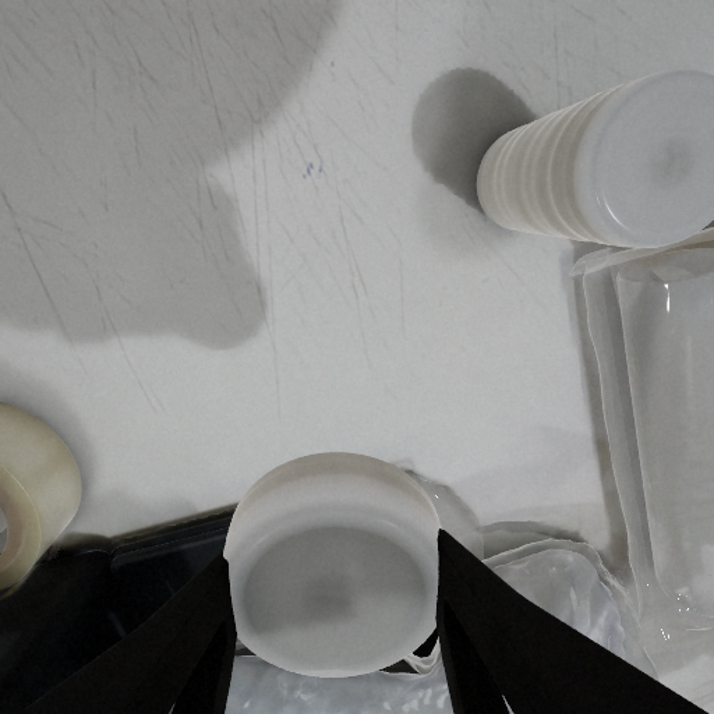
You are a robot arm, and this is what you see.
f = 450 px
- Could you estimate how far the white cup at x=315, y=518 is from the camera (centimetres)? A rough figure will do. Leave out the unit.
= 9
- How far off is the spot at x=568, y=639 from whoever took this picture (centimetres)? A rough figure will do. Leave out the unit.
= 6
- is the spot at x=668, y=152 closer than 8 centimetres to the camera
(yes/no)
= No
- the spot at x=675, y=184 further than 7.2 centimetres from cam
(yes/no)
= Yes
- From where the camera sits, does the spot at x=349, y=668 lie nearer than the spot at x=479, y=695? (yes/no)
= No
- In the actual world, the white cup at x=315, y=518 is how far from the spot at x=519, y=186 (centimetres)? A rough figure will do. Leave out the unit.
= 17
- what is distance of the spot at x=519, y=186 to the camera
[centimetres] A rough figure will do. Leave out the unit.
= 19
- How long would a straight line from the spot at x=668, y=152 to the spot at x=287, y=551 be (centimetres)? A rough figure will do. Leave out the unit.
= 16
